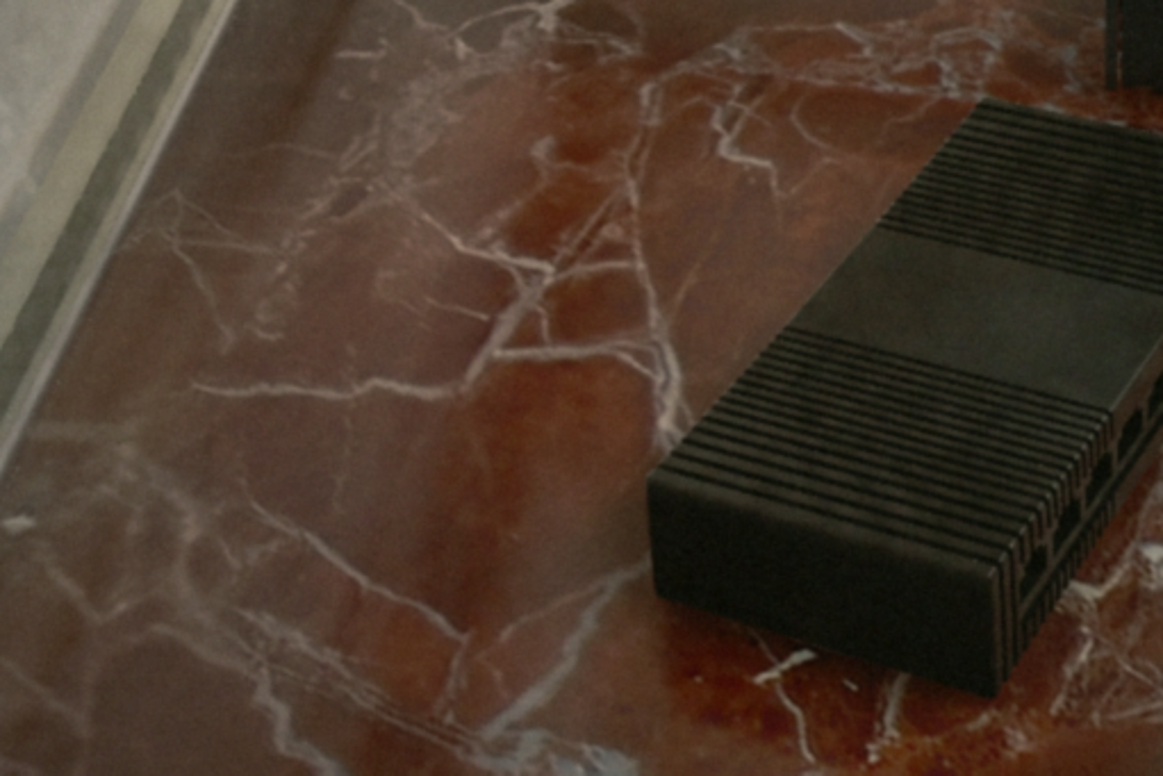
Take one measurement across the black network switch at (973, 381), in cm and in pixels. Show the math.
Actual size ~ 7.1 cm
Edge pixels: (824, 280), (1133, 490)
Size in the image = sqrt((1133 - 824)**2 + (490 - 280)**2) = 374 px
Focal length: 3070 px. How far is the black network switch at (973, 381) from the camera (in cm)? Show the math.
Depth = focal length * actual size / size in the image = 3070 * 7.1 / 374 = 58.3 cm
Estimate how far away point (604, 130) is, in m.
0.679
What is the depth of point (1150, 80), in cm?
67.7
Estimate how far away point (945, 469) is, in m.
0.530
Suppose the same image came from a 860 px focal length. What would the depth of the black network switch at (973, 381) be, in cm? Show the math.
Depth = focal length * actual size / size in the image = 860 * 7.1 / 374 = 16.3 cm
